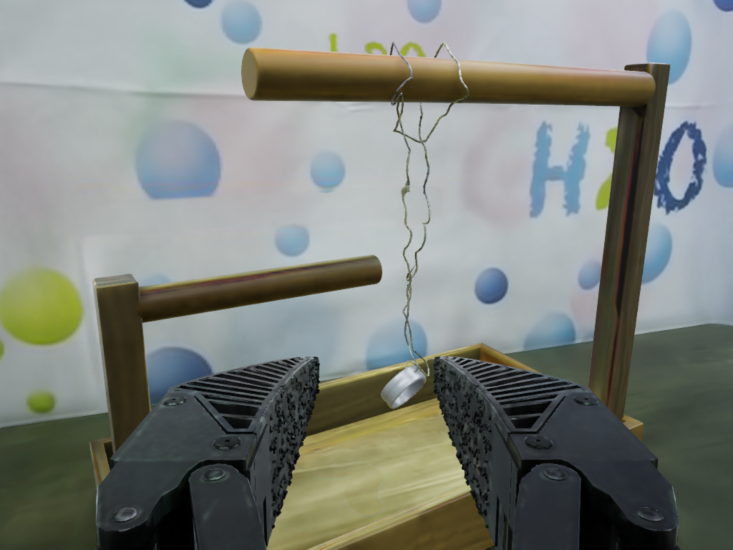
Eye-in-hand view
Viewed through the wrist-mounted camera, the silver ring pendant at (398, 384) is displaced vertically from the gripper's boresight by 3.3cm down.
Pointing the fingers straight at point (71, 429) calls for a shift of 22.1cm left and 12.5cm down.
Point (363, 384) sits 25.0cm from the gripper's fingertips.
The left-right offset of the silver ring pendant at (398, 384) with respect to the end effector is 1.1cm right.
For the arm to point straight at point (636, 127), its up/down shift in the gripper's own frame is 8.6cm up.
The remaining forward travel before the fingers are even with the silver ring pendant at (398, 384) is 7.9cm.
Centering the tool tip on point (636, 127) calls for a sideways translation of 14.3cm right.
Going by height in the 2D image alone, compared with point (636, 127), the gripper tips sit lower.
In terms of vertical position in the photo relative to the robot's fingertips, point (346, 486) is further down.
